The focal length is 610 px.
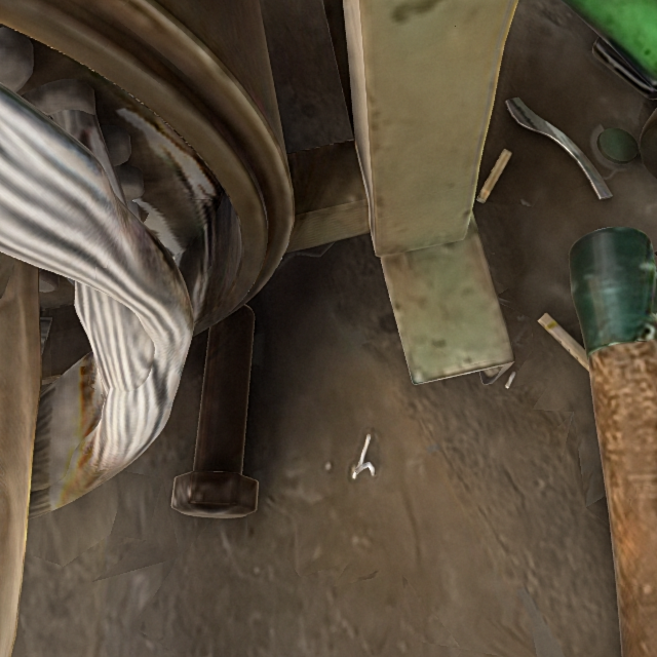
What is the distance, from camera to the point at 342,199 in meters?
0.186

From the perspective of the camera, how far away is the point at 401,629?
0.222 meters

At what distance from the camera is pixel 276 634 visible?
0.217m

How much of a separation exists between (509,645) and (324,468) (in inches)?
3.66

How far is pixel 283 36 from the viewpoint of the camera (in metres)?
0.314

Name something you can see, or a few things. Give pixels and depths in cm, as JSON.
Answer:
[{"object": "pale stick", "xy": [551, 323], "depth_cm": 27.3}, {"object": "curved grey strip", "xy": [538, 125], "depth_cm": 31.4}, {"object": "dark metal bolt", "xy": [229, 491], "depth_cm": 20.7}, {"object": "green disc", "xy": [615, 139], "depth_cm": 31.9}]

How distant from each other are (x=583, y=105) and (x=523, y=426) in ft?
0.604

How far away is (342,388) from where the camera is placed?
0.832ft

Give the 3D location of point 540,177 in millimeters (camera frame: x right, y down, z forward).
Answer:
(106, -76, 308)

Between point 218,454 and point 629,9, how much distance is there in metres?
0.286

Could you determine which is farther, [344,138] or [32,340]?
[344,138]

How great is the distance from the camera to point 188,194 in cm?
17.7

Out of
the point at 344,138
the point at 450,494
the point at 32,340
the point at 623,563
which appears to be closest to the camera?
the point at 32,340

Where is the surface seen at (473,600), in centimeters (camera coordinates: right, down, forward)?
(5.4, 10.2, 23.0)

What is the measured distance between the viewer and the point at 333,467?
0.241 metres

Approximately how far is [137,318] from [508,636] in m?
0.184

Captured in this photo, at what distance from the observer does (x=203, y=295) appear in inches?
7.66

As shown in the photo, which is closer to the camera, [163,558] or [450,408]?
[163,558]
